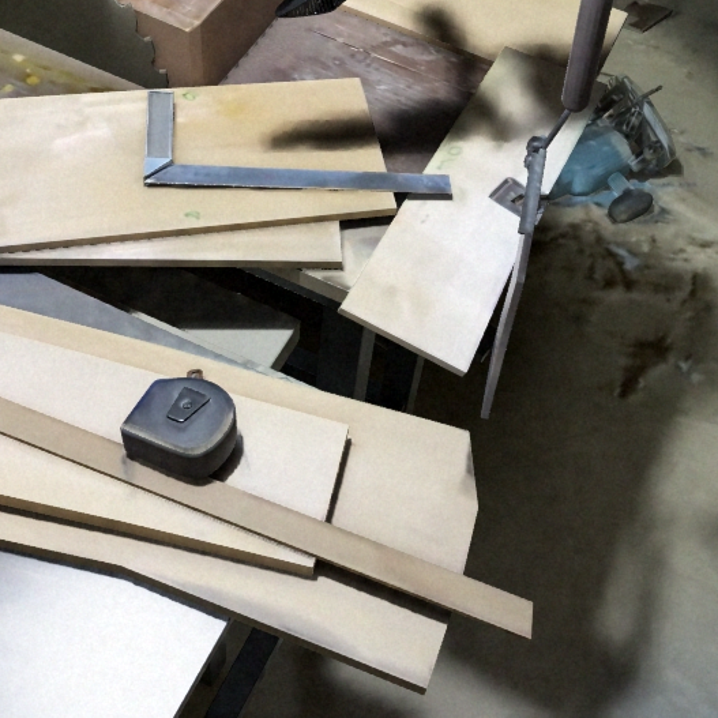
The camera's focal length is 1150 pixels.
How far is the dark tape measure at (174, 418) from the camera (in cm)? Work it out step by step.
Physical size ≈ 8.9 cm
Edge pixels: (143, 395), (227, 458)
Size in the image = √((227 - 143)² + (458 - 395)²) = 105 px
Depth = focal length · physical size / size in the image = 1150 · 8.9 / 105 = 97.5 cm
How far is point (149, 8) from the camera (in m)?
1.232
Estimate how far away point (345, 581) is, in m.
0.968
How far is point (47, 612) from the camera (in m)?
0.943
